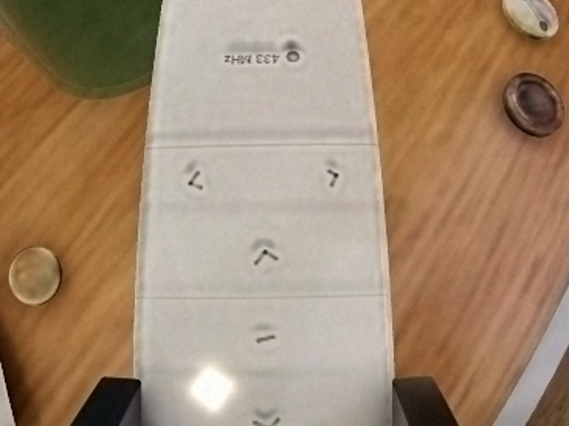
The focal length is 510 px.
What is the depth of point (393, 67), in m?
0.186
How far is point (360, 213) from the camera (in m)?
0.086
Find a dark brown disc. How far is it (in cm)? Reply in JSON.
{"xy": [540, 112], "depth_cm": 18.0}
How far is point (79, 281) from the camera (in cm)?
15.8
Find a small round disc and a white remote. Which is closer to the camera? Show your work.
Small round disc: pixel (41, 267), depth ≈ 15.5 cm
White remote: pixel (239, 226), depth ≈ 8.5 cm
Depths: 8.5 < 15.5
Closer: white remote
